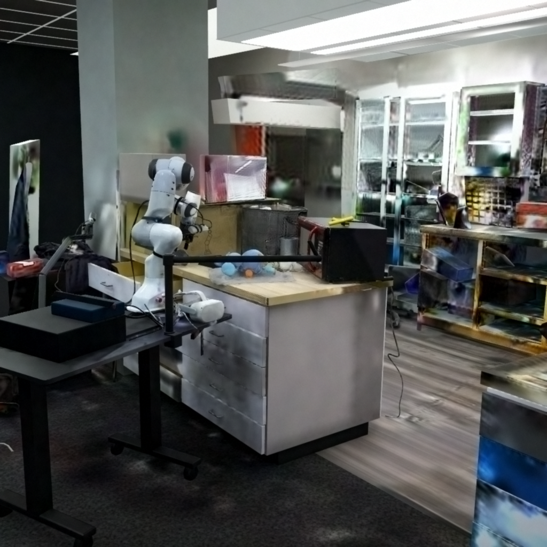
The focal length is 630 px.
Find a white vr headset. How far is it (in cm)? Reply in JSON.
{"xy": [205, 313], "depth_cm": 280.2}
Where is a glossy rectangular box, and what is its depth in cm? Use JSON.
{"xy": [210, 165], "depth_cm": 370.3}
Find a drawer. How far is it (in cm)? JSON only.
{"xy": [250, 434], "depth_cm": 303.7}
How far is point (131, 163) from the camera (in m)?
3.807
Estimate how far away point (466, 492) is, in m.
2.850
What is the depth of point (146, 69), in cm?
409.4
